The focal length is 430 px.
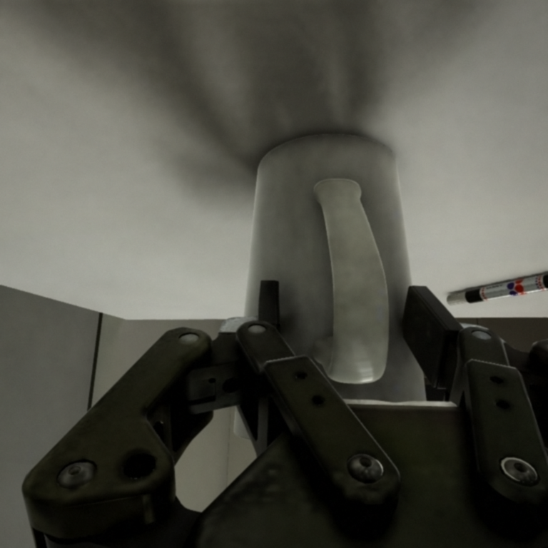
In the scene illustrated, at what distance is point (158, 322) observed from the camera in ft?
5.552

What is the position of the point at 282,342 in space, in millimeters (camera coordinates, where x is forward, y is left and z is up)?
(115, -2, -18)

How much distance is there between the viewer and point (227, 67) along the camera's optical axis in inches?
5.81

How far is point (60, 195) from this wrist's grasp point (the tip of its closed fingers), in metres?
0.185

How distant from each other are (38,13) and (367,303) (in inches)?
5.10

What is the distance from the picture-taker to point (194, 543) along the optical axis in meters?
0.066

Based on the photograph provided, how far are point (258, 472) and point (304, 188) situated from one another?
0.126 m

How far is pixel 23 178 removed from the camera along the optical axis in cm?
23.4

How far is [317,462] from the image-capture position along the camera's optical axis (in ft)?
0.241

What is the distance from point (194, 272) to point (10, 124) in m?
0.263

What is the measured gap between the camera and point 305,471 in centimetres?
7.7

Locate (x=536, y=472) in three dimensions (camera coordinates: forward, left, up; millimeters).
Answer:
(71, -44, -33)

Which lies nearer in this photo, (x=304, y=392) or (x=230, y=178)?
(x=304, y=392)

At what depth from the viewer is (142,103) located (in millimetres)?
168

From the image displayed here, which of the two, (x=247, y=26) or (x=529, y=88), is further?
(x=529, y=88)

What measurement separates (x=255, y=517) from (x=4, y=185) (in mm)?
248

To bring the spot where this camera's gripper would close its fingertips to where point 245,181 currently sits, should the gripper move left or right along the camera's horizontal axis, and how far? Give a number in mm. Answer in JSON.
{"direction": "left", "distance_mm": 42}

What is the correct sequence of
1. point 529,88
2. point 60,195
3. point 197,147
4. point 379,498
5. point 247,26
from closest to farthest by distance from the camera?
point 379,498, point 247,26, point 529,88, point 197,147, point 60,195

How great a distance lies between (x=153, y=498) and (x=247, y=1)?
0.414 ft

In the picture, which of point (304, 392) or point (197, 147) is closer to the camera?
point (304, 392)

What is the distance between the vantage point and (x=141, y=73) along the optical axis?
0.151 m

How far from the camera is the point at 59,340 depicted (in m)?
1.082

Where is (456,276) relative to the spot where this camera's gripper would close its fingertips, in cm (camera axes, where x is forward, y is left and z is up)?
(26.1, -15.8, 0.9)

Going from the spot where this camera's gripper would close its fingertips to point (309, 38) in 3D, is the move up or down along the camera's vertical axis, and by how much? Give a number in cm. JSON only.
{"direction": "up", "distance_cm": 8.6}

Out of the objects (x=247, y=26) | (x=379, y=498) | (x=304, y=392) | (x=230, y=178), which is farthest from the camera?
(x=230, y=178)

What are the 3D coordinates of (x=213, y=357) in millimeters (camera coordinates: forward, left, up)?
(117, 16, -23)

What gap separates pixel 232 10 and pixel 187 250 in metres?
0.251
